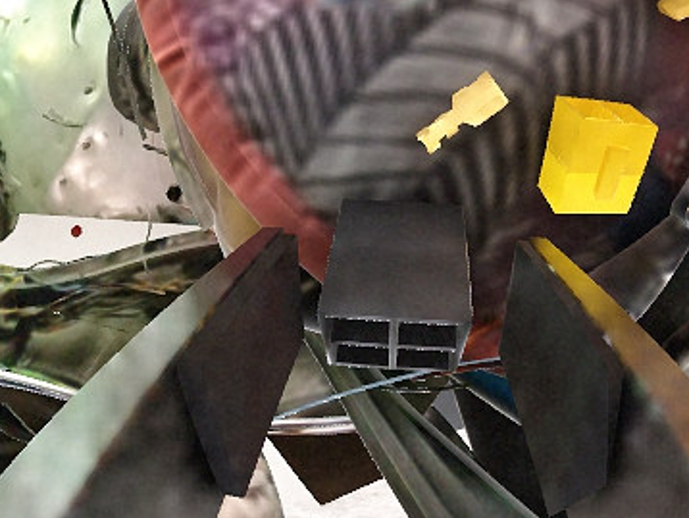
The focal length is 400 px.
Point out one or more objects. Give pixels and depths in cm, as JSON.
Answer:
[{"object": "small brass terminal", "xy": [476, 106], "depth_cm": 7.2}, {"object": "black connector block", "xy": [405, 285], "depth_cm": 7.4}, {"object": "yellow connector", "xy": [599, 151], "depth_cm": 6.3}]

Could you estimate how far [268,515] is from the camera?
315mm

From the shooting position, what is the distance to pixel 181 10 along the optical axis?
0.245ft

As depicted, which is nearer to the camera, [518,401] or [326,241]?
[518,401]

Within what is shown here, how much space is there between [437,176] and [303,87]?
0.034 metres

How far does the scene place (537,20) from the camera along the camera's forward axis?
0.061 meters

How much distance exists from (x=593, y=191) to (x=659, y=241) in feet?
0.107

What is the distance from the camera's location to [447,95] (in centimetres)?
7.1

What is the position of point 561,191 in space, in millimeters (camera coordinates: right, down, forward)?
(43, -14, 71)

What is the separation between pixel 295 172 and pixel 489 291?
65 millimetres

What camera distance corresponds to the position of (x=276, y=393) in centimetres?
6.1

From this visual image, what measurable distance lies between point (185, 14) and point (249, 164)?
1.58 inches

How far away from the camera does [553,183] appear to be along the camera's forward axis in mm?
75

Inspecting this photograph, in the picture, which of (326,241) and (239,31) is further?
(326,241)

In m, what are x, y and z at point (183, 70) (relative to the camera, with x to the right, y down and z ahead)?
(-0.039, -0.044, 0.083)

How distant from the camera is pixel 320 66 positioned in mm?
72

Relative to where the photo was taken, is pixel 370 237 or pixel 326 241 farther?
pixel 326 241

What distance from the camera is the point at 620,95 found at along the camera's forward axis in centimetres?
6.7
